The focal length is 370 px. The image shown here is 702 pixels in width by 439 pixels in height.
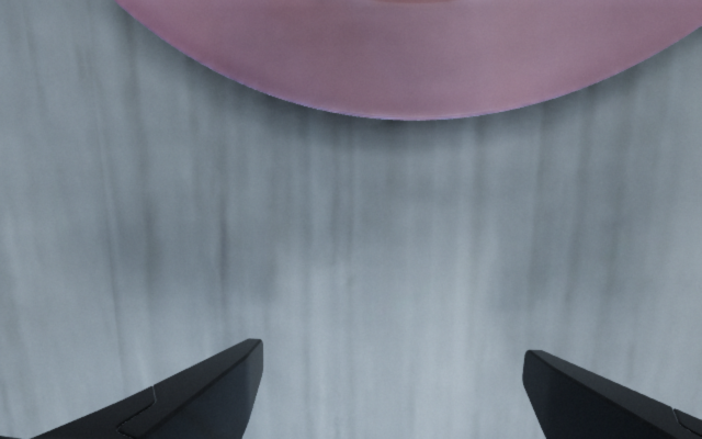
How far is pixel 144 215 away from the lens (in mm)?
127

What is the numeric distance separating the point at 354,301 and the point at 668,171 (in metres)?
0.108

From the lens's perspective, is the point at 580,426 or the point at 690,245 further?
the point at 690,245

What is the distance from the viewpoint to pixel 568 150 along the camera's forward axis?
0.383 ft

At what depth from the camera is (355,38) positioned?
101mm

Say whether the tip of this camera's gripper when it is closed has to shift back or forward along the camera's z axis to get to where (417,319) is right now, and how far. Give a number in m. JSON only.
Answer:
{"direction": "forward", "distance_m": 0.024}

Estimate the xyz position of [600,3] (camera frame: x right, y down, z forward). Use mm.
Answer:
(65, -56, 96)

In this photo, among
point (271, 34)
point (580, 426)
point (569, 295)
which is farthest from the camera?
point (569, 295)

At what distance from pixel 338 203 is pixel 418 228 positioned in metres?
0.028

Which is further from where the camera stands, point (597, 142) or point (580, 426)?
point (597, 142)

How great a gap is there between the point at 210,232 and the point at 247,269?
0.71 inches

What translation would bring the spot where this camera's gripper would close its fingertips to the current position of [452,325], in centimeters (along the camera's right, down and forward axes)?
(2.4, -0.4, 2.3)

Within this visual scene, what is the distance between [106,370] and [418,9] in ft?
0.529

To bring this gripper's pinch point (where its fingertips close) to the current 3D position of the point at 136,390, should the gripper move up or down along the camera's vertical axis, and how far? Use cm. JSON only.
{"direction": "down", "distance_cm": 2.3}

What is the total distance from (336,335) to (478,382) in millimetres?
53

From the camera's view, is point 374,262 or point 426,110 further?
point 374,262

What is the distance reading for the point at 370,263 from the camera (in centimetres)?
12.6

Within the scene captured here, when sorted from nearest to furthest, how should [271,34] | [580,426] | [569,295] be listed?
[580,426] < [271,34] < [569,295]

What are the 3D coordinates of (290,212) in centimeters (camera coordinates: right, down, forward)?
(-2.0, -0.2, 12.4)

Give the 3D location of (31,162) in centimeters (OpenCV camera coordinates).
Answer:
(-10.8, -1.9, 12.6)

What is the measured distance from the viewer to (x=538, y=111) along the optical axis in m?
0.115

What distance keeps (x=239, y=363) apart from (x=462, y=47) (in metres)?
0.098

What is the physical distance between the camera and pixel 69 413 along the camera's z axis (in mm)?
142

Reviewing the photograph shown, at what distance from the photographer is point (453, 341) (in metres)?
0.130

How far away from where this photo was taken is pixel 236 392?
0.085 meters

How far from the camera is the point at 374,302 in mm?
129

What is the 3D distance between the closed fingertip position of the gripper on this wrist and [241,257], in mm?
61
